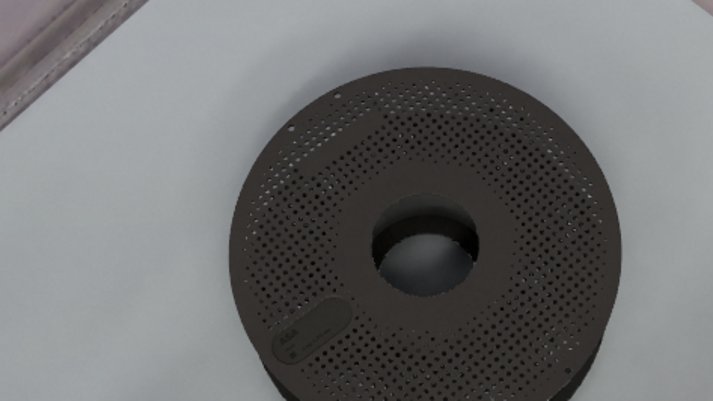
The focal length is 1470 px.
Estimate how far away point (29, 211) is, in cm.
83.3
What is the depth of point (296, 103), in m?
0.86
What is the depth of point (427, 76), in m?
0.79
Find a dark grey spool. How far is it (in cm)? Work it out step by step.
Location: (356, 220)
Endpoints: (229, 238), (620, 238)
Span in the image = 620 - 229 = 391 px
True span ≈ 20.0 cm
Distance = focal length × true span / span in the image = 1470 × 20.0 / 391 = 75.2 cm
